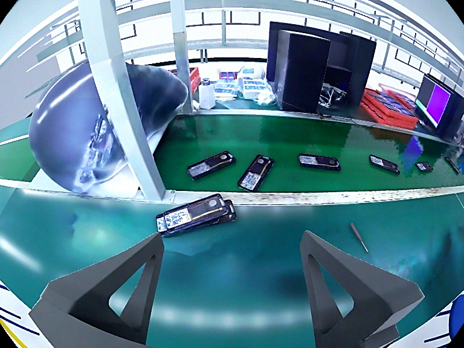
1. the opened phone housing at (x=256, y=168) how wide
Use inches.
2.2 inches.
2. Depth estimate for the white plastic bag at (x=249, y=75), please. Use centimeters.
94.5 centimeters.
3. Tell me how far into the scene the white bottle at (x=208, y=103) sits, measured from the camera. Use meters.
0.751 meters.
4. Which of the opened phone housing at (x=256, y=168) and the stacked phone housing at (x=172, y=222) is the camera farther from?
The opened phone housing.
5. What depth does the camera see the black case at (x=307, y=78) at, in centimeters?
65.7 centimeters.
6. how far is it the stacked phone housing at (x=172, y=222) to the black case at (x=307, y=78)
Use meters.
0.707 meters.
